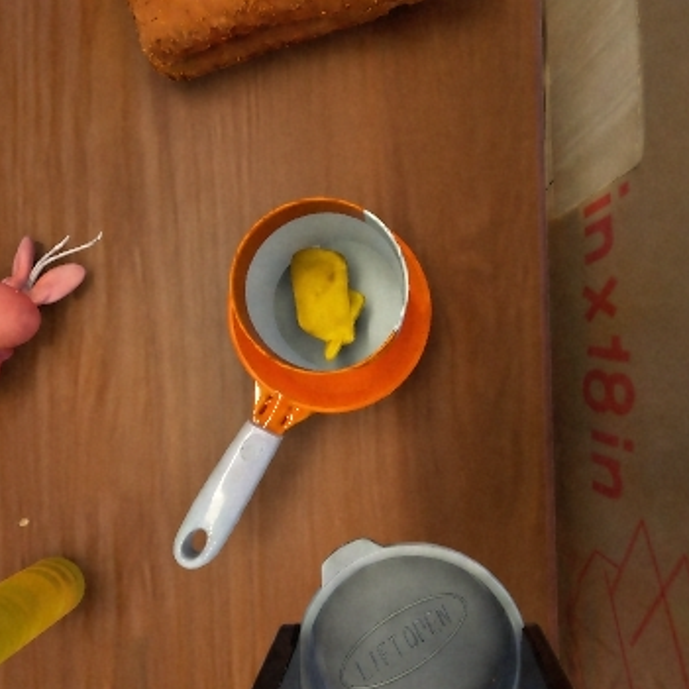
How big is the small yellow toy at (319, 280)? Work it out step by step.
Real size ≈ 4.4 cm
Edge pixels: (316, 247), (327, 341)
Size in the image = √((327 - 316)² + (341 - 247)²) = 95 px
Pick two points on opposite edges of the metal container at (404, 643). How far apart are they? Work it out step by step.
Real size ≈ 6.3 cm
Edge pixels: (300, 643), (519, 643)
Size in the image = 519 - 300 = 219 px
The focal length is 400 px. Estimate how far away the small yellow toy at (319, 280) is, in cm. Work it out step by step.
Distance = focal length × real size / size in the image = 400 × 4.4 / 95 = 18.5 cm
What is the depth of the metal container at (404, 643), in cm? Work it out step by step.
Distance = focal length × real size / size in the image = 400 × 6.3 / 219 = 11.5 cm
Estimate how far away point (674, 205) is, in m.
0.168
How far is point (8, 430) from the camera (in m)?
0.201
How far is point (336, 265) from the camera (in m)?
0.180
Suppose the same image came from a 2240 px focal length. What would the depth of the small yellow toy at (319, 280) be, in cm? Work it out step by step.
Distance = focal length × real size / size in the image = 2240 × 4.4 / 95 = 103.7 cm
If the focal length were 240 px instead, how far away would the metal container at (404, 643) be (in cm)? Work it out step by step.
Distance = focal length × real size / size in the image = 240 × 6.3 / 219 = 6.9 cm
